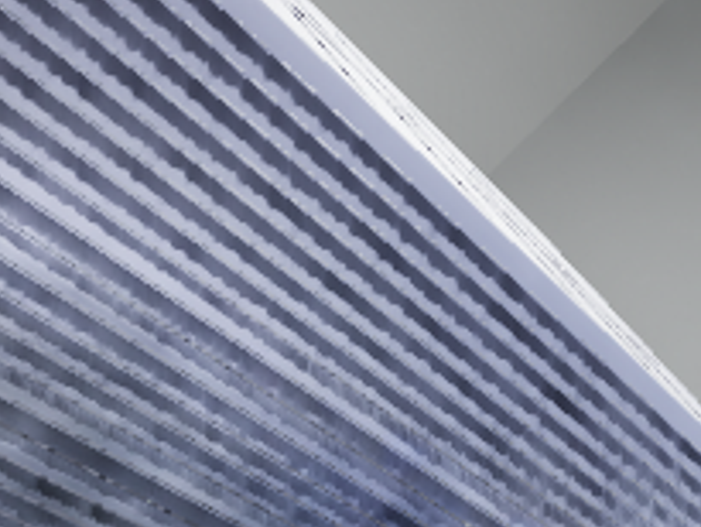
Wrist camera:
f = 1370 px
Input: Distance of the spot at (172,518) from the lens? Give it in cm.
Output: Roughly 45.4 centimetres from the viewpoint.
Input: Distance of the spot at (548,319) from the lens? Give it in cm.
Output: Roughly 47.2 centimetres from the viewpoint.
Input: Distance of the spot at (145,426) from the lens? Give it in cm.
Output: Roughly 42.7 centimetres from the viewpoint.
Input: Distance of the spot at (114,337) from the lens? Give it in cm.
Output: Roughly 40.4 centimetres from the viewpoint.
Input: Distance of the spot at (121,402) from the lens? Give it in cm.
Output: Roughly 41.9 centimetres from the viewpoint.
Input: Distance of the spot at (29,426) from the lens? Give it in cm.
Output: Roughly 41.0 centimetres from the viewpoint.
